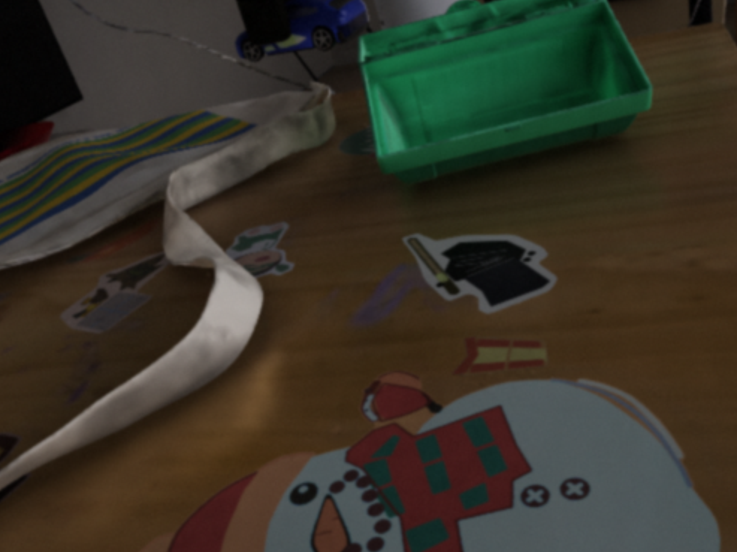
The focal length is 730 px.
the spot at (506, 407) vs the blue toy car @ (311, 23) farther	blue toy car @ (311, 23)
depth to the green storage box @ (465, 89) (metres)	0.415
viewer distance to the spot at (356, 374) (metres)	0.263
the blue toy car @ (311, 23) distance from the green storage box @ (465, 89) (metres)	0.110
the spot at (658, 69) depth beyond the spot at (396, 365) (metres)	0.191
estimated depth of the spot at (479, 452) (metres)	0.214
